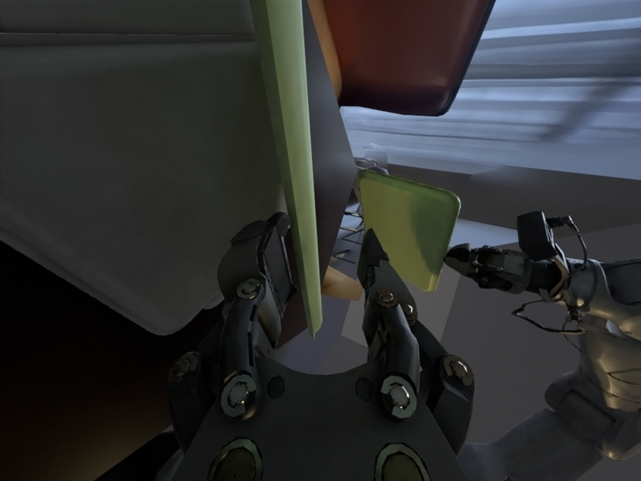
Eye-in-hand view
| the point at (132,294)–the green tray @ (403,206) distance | 40.2 cm |
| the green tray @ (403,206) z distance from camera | 39.0 cm |
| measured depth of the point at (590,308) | 28.7 cm |
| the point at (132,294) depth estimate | 15.0 cm |
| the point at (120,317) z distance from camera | 17.3 cm |
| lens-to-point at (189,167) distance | 16.2 cm |
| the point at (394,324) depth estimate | 6.9 cm |
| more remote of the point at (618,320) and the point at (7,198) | the point at (618,320) |
